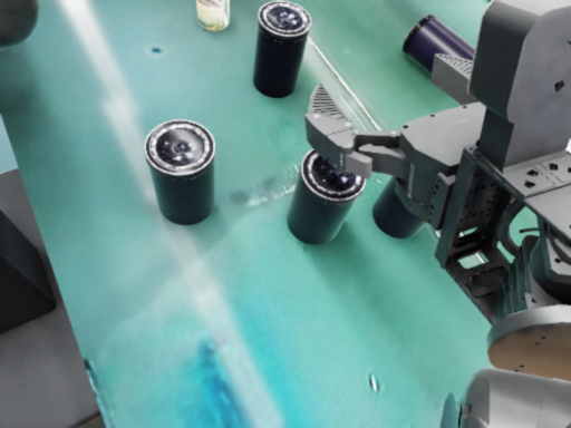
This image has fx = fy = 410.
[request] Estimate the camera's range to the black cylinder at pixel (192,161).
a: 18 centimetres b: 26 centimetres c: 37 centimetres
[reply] c: 37 centimetres
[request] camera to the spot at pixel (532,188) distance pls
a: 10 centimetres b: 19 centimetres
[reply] b: 19 centimetres
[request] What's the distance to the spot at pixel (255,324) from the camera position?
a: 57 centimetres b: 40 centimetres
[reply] b: 40 centimetres
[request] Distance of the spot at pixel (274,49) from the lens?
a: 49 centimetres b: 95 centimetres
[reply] a: 49 centimetres
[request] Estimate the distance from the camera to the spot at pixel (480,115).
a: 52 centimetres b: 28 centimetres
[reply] b: 28 centimetres
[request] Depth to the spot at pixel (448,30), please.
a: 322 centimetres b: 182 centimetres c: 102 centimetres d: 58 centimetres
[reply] d: 58 centimetres
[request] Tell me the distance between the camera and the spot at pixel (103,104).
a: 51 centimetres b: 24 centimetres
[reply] a: 51 centimetres
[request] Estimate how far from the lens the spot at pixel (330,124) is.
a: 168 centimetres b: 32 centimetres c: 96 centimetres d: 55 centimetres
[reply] b: 32 centimetres
